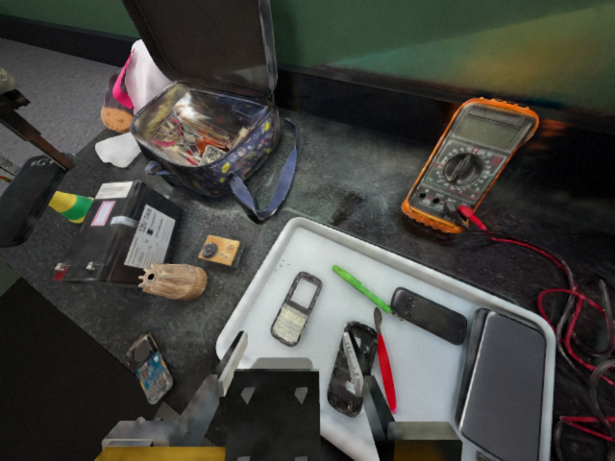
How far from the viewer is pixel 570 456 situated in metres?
0.20

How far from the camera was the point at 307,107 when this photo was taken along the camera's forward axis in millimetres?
428

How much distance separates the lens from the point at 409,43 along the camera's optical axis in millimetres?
279

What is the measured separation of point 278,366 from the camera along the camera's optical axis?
65 millimetres

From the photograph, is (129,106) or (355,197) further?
(129,106)

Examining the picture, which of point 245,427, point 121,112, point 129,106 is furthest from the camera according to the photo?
point 121,112

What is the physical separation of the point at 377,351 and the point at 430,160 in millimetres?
289

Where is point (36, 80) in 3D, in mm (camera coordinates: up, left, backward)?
(530, 957, -641)

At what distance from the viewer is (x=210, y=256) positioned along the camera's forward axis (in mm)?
296

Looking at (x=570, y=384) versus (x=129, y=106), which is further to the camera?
(x=129, y=106)

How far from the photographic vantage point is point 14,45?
2.553 ft

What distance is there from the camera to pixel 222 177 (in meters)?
0.32

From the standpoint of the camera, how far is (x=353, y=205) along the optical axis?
0.34 meters

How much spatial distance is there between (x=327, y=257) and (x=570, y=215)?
40.0 centimetres

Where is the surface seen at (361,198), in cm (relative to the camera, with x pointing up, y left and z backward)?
(6.1, -10.2, -34.3)

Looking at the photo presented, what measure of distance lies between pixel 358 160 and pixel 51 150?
474 millimetres

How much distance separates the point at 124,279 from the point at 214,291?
11.7 centimetres
